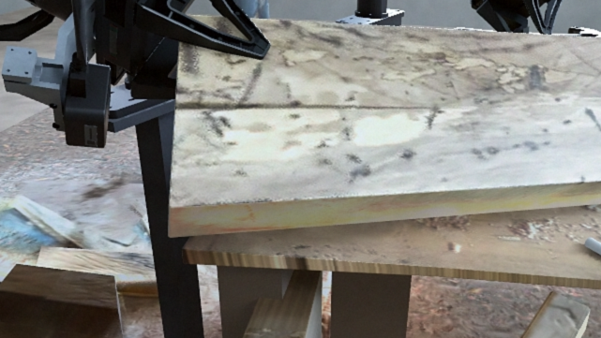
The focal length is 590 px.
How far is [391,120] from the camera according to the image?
400 mm

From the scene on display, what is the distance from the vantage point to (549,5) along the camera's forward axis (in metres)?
0.673

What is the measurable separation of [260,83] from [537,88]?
0.719 feet

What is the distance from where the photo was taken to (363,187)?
0.370m

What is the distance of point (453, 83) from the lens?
430 mm

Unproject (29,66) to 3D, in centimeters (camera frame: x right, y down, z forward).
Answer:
(-15.0, -5.7, 34.3)

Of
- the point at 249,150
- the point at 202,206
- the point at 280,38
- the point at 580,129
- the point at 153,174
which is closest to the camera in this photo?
the point at 202,206

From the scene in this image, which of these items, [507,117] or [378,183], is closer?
[378,183]

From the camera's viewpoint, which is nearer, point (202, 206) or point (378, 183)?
point (202, 206)

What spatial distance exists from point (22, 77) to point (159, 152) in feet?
1.402

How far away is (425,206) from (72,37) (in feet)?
0.820

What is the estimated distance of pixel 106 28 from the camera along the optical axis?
38.6cm

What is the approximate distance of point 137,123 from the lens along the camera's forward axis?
2.267 ft

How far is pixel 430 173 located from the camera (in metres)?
0.388

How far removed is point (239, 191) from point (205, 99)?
0.211 feet

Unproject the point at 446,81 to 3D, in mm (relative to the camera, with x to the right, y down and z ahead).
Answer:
(107, -64, 429)

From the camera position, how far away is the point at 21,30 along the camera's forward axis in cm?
41.9
